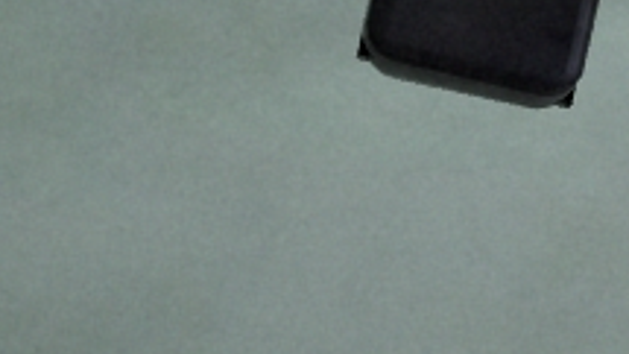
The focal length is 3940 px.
point column 449, row 209 camera range - 71.7 cm.
point column 449, row 209 → point column 305, row 62 length - 4.8 cm.
lens-to-point column 179, row 241 distance - 70.7 cm.
range to point column 305, row 62 - 74.6 cm.
point column 83, row 194 distance from viewpoint - 71.6 cm.
point column 209, row 103 depth - 73.6 cm.
